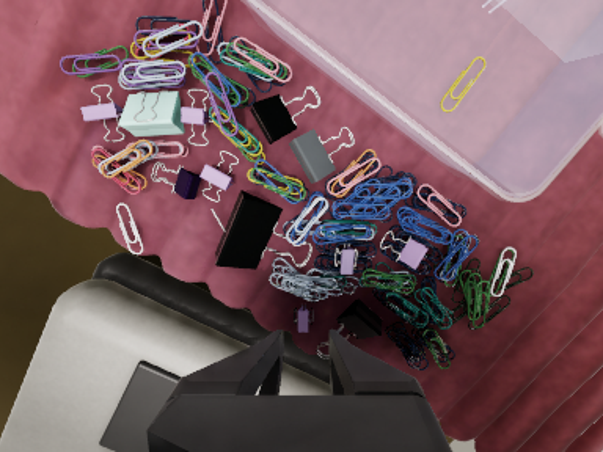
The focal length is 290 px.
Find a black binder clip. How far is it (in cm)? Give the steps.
Location: (272, 120)
Edges: (259, 125), (317, 92)
Apparent size = √((317 - 259)² + (125 - 92)²) = 67 px
True size ≈ 3.4 cm
Depth = focal length · true size / apparent size = 290 · 3.4 / 67 = 14.7 cm
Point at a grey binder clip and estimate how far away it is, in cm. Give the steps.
Location: (321, 168)
Edges: (300, 163), (351, 133)
Apparent size = √((351 - 300)² + (163 - 133)²) = 59 px
True size ≈ 3.1 cm
Depth = focal length · true size / apparent size = 290 · 3.1 / 59 = 15.2 cm
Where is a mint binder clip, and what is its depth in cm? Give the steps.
Location: (143, 116)
Edges: (152, 92), (152, 136)
Apparent size = 136 - 92 = 44 px
True size ≈ 2.1 cm
Depth = focal length · true size / apparent size = 290 · 2.1 / 44 = 13.8 cm
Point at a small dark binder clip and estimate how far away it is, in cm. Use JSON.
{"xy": [182, 184], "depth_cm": 14.9}
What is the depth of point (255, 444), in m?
0.066
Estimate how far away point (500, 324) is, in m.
0.176
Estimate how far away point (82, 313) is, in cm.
36.5
